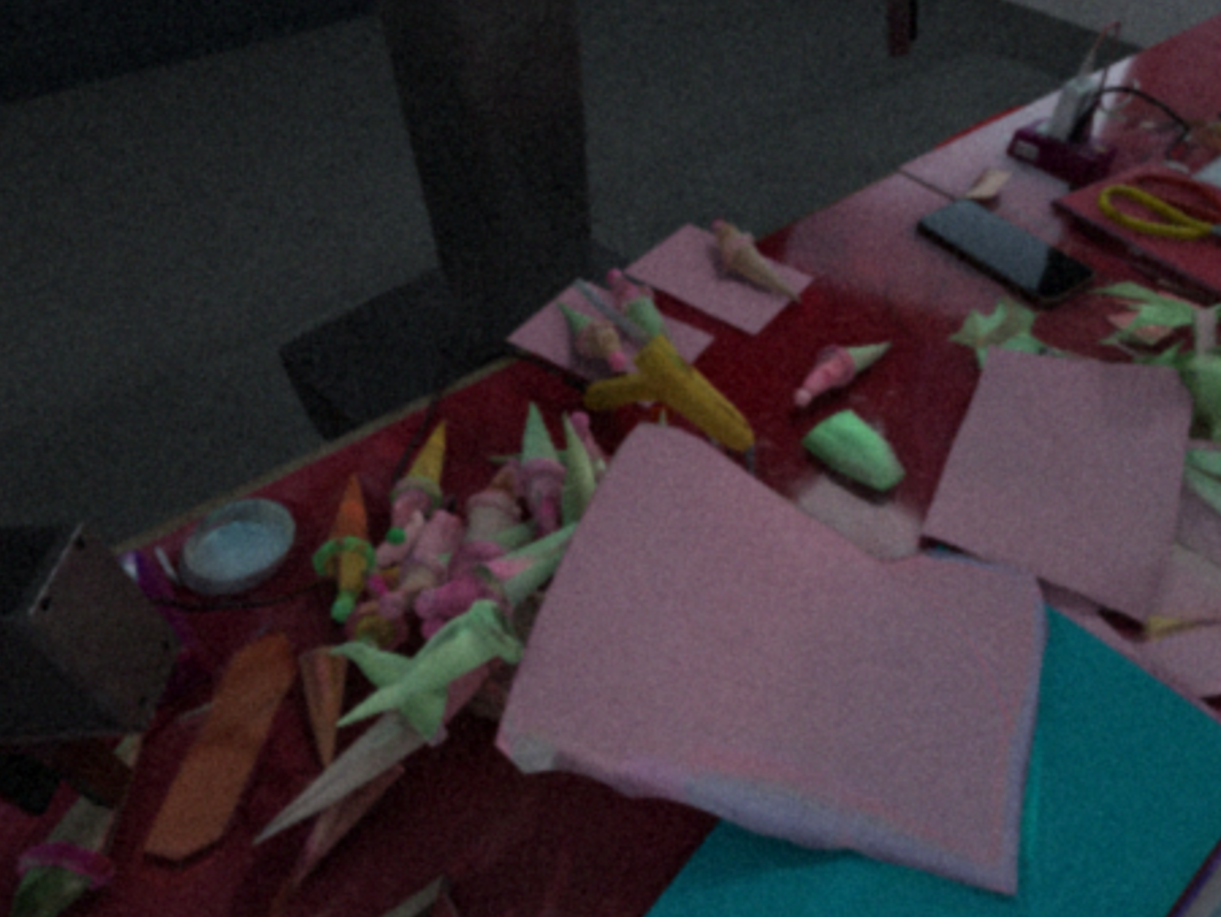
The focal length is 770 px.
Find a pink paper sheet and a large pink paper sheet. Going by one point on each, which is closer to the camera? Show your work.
Pink paper sheet: at (1045, 462), depth: about 56.6 cm
Large pink paper sheet: at (647, 649), depth: about 39.5 cm
Depths: 39.5 < 56.6
Closer: large pink paper sheet
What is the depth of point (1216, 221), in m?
0.75
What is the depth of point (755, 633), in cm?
43.4
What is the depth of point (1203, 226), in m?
0.74
